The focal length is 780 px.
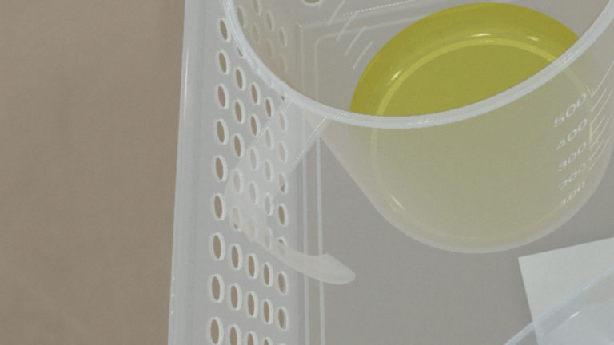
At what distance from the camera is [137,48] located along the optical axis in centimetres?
33.4

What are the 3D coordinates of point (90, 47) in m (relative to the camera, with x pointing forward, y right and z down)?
(0.343, -0.095, -0.055)

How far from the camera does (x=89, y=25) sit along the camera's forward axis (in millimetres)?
348

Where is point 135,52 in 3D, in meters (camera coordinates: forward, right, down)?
(0.333, -0.073, -0.051)

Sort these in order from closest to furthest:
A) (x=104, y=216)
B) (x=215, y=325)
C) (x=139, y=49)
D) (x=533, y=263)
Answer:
(x=533, y=263), (x=215, y=325), (x=104, y=216), (x=139, y=49)

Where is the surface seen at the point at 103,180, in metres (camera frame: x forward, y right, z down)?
(0.315, -0.082, 0.003)

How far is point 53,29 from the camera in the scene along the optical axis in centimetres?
35.4

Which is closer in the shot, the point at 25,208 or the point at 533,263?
the point at 533,263

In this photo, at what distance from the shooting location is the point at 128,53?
0.34 m

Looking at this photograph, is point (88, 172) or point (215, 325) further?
point (88, 172)

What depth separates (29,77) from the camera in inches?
13.70

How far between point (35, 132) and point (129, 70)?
0.05m

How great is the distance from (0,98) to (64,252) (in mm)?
87

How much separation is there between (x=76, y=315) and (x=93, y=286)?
13 mm

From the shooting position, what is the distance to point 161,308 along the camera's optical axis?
0.937 feet

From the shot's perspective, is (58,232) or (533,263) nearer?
(533,263)

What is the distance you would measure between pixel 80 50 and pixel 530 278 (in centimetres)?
21.5

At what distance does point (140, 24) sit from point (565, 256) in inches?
7.94

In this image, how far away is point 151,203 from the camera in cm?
30.3

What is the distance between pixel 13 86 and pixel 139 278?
118mm

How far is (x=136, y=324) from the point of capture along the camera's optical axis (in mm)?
287

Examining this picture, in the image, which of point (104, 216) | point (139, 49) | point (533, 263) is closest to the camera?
point (533, 263)

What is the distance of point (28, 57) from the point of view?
35.3cm
